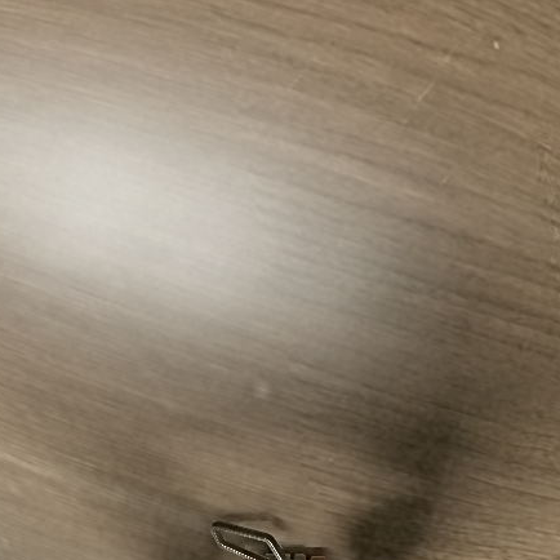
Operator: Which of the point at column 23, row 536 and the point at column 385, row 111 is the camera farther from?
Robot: point at column 23, row 536
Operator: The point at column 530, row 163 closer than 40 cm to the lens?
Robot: Yes
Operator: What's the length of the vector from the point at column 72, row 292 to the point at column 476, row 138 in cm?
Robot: 13.9
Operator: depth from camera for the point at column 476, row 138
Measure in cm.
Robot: 16.7
